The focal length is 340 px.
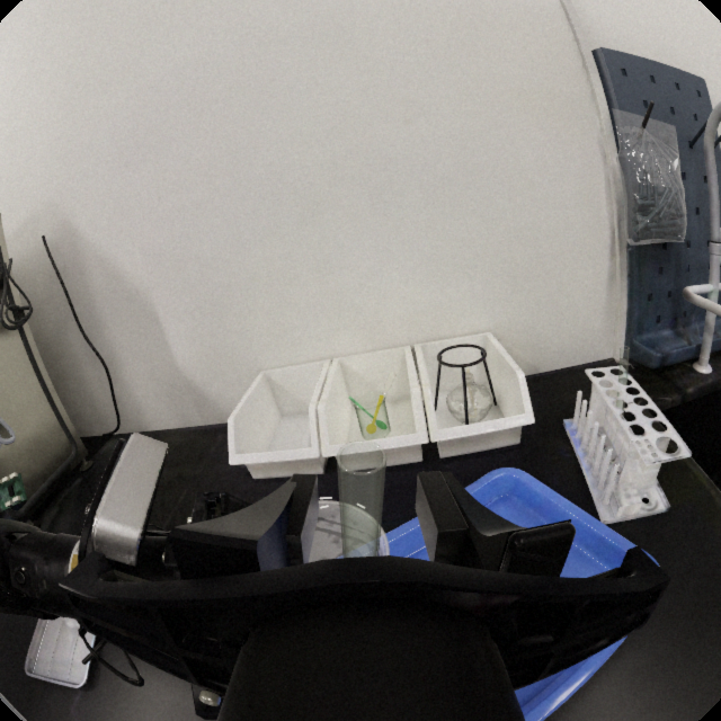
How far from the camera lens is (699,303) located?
0.384 m

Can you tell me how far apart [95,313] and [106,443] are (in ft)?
1.254

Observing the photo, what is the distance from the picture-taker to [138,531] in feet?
0.336

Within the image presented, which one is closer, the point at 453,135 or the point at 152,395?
the point at 453,135

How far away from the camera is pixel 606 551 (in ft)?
0.865

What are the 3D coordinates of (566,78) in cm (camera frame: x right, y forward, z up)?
(40.6, 41.9, 55.7)

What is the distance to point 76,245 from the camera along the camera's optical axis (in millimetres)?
600

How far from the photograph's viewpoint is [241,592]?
0.049 metres

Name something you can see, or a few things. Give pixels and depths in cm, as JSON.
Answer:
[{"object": "white test tube rack", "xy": [632, 484], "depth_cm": 31.8}, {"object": "empty white bin", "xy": [278, 434], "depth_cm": 67.6}, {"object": "black tripod stand", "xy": [438, 376], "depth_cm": 58.5}]

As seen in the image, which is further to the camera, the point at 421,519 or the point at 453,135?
the point at 453,135

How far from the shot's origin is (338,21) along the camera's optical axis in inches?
16.17

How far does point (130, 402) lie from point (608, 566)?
1.041 metres

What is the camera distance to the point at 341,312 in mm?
649

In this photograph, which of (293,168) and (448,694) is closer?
(448,694)

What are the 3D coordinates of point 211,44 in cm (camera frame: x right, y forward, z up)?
(-29.9, 42.4, 63.3)

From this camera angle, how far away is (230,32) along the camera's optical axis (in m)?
0.414

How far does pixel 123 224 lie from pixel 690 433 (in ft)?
4.403

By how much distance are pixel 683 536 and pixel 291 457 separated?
1.855ft
